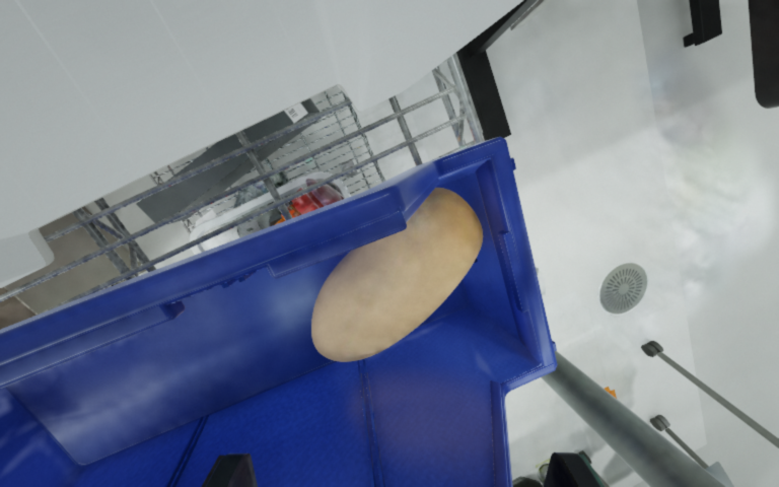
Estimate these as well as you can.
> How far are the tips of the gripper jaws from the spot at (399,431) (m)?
about 0.070 m
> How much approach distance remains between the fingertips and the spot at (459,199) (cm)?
about 7.8 cm
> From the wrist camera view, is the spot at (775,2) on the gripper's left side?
nope
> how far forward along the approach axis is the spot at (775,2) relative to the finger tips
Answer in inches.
about 6.0 in
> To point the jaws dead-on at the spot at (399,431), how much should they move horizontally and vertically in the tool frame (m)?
0.002 m to the right and 0.055 m down
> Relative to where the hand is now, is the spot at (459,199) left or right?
right
